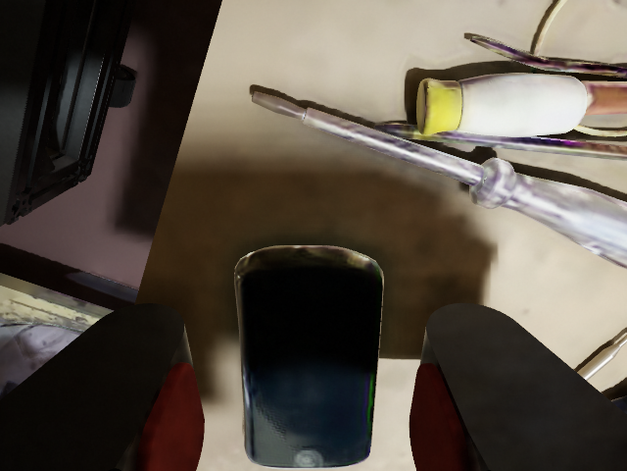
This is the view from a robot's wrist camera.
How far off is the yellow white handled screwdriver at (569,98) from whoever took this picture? Approx. 3.9 in
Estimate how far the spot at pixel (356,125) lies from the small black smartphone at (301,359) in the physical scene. Approx. 2.9 in
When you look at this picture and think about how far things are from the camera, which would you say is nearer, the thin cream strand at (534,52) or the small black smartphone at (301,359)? The thin cream strand
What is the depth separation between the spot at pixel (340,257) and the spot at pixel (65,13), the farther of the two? Approx. 10.2 in
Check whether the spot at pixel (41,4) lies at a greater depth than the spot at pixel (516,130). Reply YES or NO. YES
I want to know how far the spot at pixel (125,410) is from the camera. Approx. 3.5 in
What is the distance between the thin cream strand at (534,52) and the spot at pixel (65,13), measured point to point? Approx. 16.4 in
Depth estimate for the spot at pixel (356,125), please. Approx. 4.3 in
